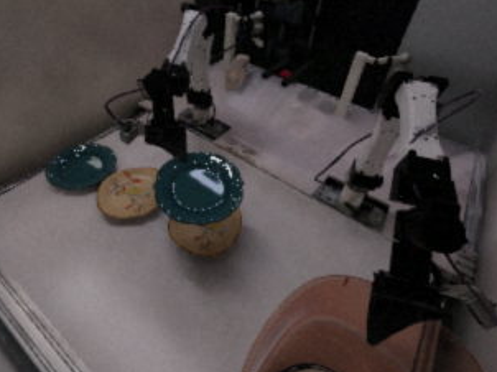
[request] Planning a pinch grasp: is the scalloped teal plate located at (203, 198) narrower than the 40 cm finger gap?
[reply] yes
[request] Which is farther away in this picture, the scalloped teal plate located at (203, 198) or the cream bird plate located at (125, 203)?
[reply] the cream bird plate
